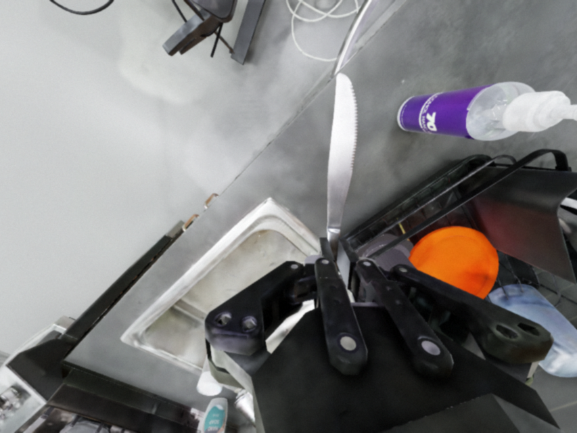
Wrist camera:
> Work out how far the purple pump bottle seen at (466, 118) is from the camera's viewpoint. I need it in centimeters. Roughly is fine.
19 cm
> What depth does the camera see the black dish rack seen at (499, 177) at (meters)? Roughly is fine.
0.22 m
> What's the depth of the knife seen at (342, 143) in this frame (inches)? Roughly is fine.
5 in
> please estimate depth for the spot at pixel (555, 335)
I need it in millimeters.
310 mm
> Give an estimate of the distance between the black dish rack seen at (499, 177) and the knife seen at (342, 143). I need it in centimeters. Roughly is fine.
21 cm
